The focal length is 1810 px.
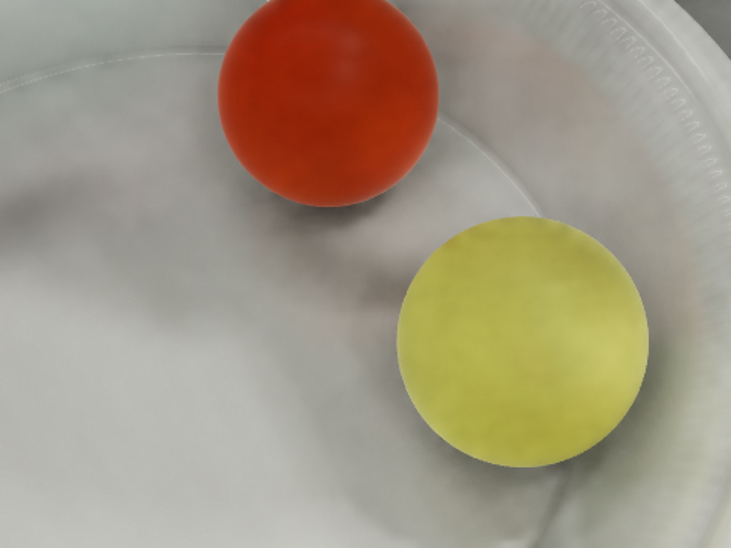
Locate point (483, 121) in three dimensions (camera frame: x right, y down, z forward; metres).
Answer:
(0.022, -0.029, 0.340)

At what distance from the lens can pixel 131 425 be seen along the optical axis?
0.308 metres

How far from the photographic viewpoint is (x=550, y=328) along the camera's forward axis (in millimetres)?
268

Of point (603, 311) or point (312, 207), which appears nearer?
point (603, 311)

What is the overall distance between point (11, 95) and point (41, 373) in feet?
0.225

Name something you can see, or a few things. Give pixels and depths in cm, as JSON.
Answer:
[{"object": "yellow ball", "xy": [542, 360], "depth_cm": 26.8}, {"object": "orange red ball", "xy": [369, 81], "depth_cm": 30.5}]

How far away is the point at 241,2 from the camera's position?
359mm

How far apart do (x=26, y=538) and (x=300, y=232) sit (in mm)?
76

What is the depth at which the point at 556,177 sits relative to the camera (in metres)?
0.328

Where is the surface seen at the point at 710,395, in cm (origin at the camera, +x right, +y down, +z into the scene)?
(5.3, 1.9, 27.9)

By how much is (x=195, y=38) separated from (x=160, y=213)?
1.72 inches

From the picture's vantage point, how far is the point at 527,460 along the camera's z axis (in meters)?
0.279

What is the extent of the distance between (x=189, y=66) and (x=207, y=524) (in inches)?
4.13

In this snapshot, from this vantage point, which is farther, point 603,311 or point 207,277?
point 207,277

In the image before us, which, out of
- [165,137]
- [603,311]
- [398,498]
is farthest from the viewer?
[165,137]

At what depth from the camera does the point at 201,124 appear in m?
0.350

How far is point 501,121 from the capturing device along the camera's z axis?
0.338 m

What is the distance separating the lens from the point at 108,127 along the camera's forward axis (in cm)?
35.1
